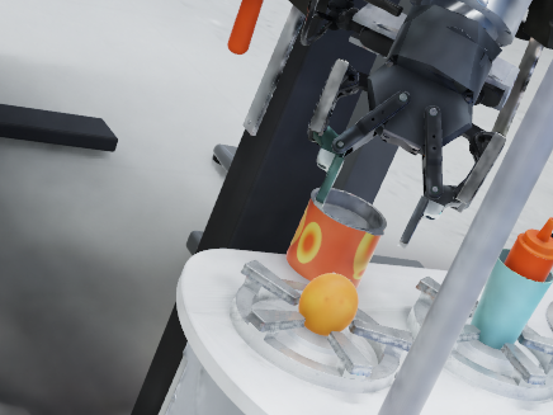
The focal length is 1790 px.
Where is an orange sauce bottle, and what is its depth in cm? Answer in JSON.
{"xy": [515, 263], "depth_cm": 137.3}
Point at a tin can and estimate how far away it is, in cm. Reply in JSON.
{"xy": [330, 245], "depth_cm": 139.7}
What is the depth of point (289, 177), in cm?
170.7
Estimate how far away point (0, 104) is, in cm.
256.9
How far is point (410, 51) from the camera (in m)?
1.315
